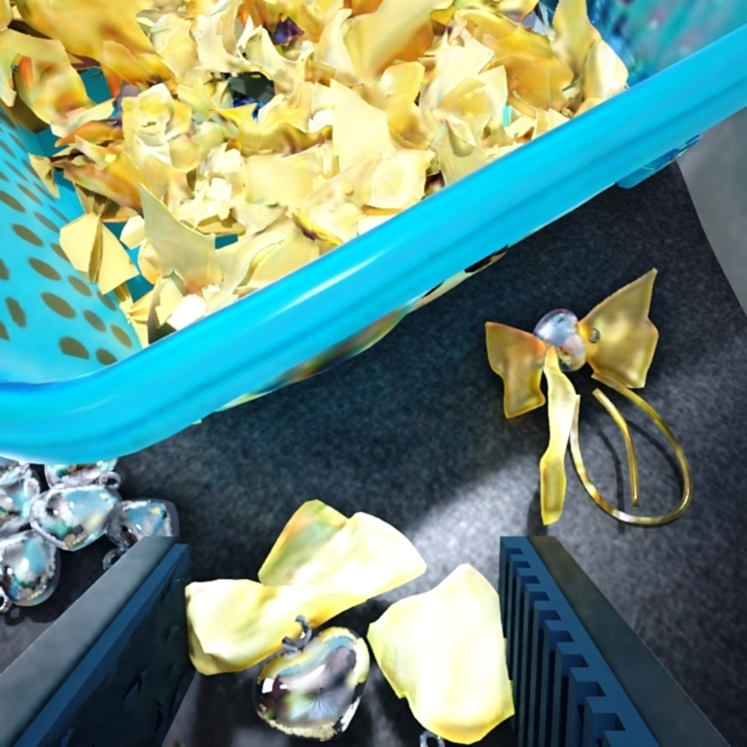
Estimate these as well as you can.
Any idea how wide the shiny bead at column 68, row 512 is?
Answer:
It's about 1.5 cm across.
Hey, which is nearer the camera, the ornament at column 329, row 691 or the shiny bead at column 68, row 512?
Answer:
Pretty sure it's the ornament.
